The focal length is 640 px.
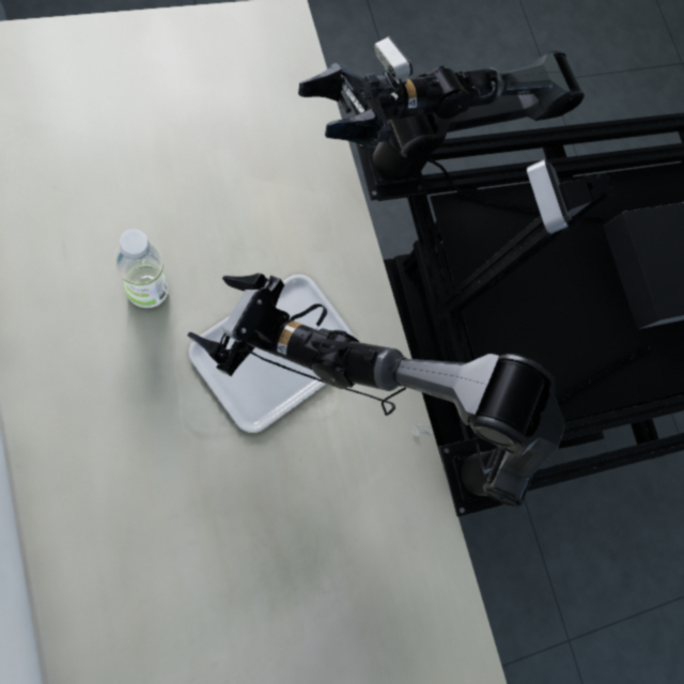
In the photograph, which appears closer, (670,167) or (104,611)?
(104,611)

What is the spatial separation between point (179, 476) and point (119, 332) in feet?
0.87

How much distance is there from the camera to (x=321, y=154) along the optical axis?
1245mm

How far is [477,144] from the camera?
1304mm

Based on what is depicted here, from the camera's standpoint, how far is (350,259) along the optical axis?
120.4 cm

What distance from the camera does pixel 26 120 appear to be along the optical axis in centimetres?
114.6

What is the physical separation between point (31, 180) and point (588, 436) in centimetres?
158.6

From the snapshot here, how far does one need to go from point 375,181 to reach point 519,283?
13.85 inches

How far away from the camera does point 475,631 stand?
1.09 meters

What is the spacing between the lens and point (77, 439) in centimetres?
103.5

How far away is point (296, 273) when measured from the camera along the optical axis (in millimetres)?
1177

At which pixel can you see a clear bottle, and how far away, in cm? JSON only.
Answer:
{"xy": [154, 288], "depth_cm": 103.0}

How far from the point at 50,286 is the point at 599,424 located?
3.354 ft

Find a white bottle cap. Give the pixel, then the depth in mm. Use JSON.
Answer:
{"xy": [134, 238], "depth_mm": 901}

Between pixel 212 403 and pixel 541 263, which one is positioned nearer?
pixel 212 403

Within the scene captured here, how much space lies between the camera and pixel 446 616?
3.551 ft

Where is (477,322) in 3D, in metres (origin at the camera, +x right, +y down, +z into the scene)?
(0.261, -0.038, 1.235)

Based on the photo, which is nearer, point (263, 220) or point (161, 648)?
point (161, 648)

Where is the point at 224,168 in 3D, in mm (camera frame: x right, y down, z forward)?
(-220, -326, 1199)
